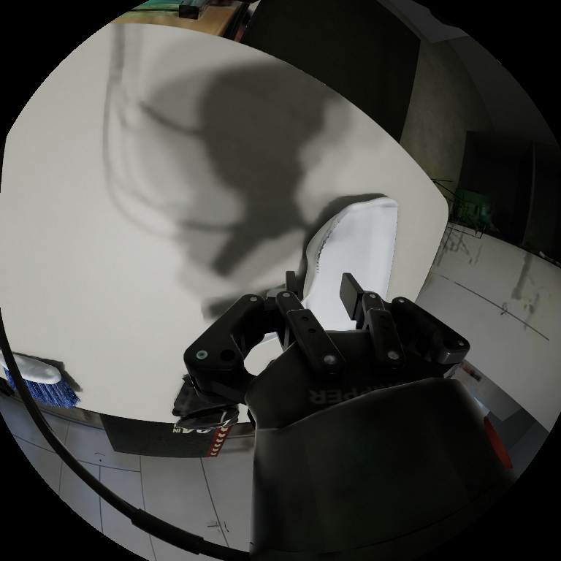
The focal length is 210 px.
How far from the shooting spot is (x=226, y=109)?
16.7 centimetres

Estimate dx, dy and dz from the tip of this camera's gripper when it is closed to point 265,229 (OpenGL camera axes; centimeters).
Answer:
(-4.7, 6.0, -7.1)

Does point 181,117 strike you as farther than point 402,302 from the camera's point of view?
Yes

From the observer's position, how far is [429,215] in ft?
1.137

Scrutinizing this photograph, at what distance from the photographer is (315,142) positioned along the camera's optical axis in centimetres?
21.6

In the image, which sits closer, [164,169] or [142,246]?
[164,169]

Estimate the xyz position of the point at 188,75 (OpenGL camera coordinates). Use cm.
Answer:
(-9.6, 21.3, -13.3)

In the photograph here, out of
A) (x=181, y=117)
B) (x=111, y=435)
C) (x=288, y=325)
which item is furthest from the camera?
(x=111, y=435)

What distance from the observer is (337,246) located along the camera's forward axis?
285 millimetres

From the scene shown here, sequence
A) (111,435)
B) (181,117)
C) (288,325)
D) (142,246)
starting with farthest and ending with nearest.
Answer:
(111,435)
(142,246)
(181,117)
(288,325)

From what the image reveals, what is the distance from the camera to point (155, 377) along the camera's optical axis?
0.863 feet

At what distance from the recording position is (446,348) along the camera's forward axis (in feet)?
0.248

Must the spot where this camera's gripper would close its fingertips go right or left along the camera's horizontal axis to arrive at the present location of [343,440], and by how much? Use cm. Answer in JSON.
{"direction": "left", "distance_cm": 1.8}

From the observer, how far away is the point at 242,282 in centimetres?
25.7

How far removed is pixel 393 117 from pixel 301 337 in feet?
5.892

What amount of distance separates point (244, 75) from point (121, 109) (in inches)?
5.33

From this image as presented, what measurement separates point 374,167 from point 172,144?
26.3 centimetres

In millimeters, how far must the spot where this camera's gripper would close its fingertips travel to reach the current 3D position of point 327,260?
127

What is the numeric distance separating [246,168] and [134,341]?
0.841ft

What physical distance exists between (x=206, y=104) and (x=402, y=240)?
36.6 centimetres

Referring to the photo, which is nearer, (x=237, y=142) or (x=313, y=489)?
(x=313, y=489)

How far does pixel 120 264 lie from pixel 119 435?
1269 millimetres

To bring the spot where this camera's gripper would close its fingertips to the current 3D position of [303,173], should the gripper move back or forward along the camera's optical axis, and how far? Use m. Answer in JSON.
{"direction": "forward", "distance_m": 0.059}

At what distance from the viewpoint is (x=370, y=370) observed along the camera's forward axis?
0.238 ft

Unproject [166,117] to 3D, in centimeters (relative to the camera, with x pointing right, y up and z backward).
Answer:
(-11.4, 16.3, -14.9)

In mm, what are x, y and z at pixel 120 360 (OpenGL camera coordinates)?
(-228, -114, -230)

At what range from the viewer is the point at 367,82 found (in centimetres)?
92.2
